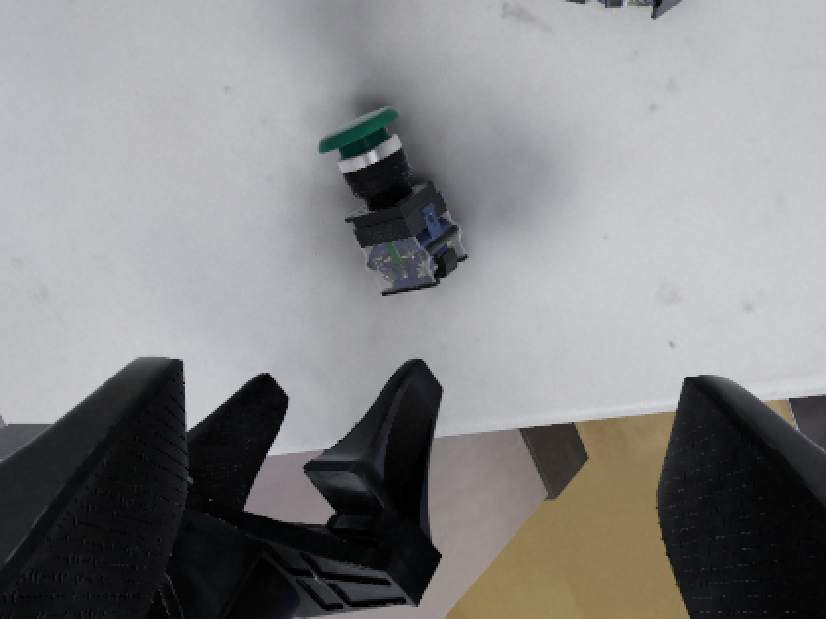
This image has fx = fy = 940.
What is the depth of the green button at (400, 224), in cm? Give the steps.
True size ≈ 7.9 cm
Edge pixels: (349, 122), (432, 287)
Apparent size = √((432 − 349)² + (287 − 122)²) = 185 px
Depth = focal length × true size ÷ apparent size = 940 × 7.9 ÷ 185 = 40.1 cm
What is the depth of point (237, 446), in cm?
39.7
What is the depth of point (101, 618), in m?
0.098
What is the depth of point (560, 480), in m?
1.337
